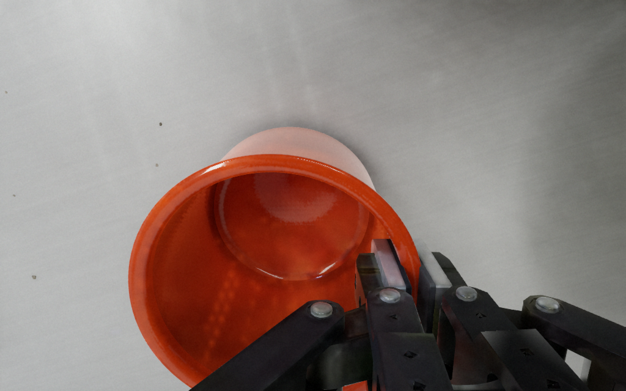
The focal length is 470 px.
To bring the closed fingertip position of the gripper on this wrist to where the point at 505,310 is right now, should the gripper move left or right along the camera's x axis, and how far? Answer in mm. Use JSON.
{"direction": "right", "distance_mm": 22}

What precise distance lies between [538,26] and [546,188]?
0.07m

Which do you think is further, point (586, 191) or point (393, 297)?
point (586, 191)

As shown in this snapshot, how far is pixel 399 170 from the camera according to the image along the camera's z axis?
0.712 ft

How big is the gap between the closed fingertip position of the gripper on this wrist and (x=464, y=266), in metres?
0.08

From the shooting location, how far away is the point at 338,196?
0.21 meters

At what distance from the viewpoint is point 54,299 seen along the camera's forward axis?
0.805ft

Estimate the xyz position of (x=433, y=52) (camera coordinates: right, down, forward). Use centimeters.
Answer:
(5.1, -6.0, 19.9)

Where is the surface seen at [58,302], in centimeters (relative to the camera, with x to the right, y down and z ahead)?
(-13.3, 5.6, 24.6)

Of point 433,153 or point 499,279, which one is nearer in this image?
point 433,153

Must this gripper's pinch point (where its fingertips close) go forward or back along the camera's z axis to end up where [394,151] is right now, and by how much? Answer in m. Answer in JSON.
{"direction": "forward", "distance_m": 0.045}

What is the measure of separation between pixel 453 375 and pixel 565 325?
0.03 m

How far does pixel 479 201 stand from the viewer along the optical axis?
0.725 feet

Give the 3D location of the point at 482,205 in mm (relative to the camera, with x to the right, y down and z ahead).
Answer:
(80, 5, 222)

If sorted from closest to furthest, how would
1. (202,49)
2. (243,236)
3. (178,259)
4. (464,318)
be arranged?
(464,318) → (178,259) → (202,49) → (243,236)

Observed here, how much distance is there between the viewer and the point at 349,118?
0.688 ft

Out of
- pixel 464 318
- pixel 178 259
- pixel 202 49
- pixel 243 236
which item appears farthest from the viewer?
pixel 243 236

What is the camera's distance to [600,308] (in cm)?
23.9

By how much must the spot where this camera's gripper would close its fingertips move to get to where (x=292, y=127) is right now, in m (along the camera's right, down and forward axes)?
(-0.038, -0.053, 0.034)

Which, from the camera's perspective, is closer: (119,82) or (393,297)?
(393,297)

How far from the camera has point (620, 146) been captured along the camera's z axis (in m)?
0.21

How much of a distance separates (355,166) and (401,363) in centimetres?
9.9

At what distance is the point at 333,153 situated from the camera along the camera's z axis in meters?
0.17

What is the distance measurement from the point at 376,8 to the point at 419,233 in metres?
0.10

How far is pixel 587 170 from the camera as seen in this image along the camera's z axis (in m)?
0.21

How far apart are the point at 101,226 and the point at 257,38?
118 millimetres

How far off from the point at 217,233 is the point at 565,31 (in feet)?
0.57
